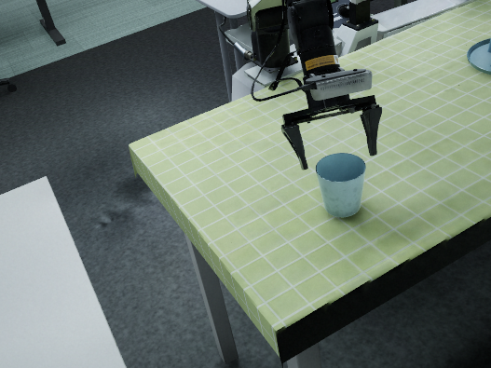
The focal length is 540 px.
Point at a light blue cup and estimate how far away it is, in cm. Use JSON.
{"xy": [346, 202], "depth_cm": 83.4}
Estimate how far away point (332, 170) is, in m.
0.877
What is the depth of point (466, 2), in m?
1.406
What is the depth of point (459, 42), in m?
1.250
